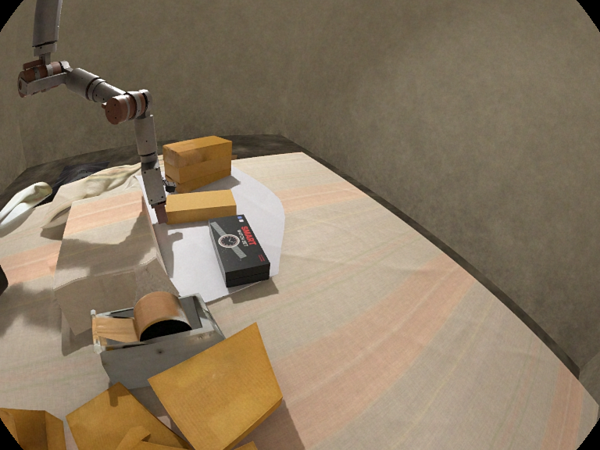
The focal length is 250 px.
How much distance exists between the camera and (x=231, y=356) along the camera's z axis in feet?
0.897

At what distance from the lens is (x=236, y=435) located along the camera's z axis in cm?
18.9

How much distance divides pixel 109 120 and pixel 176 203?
1.011ft

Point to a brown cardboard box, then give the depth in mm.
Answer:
[230, 389], 234 mm

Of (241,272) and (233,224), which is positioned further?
(233,224)

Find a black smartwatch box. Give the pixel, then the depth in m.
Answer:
[237,246], 0.501 m

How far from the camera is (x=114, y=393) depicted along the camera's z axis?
21.0cm

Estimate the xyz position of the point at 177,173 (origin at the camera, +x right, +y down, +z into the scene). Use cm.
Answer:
(-38.0, -16.2, 68.9)

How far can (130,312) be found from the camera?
291mm

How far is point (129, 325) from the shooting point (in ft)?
0.896

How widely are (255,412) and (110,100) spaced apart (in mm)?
554

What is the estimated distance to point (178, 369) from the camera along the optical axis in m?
0.241

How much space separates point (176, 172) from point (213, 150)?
14.5 centimetres

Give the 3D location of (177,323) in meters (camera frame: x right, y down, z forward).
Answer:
(-0.161, 0.129, 0.279)

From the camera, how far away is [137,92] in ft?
1.235

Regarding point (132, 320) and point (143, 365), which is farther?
point (132, 320)

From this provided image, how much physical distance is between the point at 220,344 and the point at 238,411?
0.315ft

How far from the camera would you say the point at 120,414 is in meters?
0.190

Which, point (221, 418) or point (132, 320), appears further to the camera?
point (132, 320)
